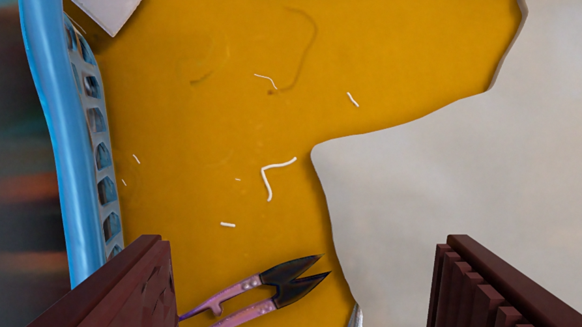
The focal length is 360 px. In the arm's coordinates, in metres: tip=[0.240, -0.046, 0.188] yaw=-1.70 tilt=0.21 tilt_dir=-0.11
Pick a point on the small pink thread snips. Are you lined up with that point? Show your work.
Small pink thread snips: pixel (284, 273)
Spot straight below the gripper: (297, 213)
Gap right in the image ≈ -0.008 m
Gap up in the image ≈ -0.035 m
Image right, in the arm's axes = (cos(yaw), sin(yaw)) = (cos(-1.70), sin(-1.70)) = (-0.129, -0.992)
Image up, in the arm's axes = (-sin(yaw), cos(yaw)) = (0.992, -0.129)
Move = gap right × image right + gap up × image up = -0.008 × (-0.129, -0.992) + (-0.035) × (0.992, -0.129) = (-0.034, 0.012) m
Target = tip + move = (0.240, -0.046) + (-0.034, 0.012) = (0.206, -0.034) m
Distance to move = √((-0.034)² + 0.012²) = 0.036 m
Lined up (within 0.02 m)? 0.036 ≥ 0.02, so no
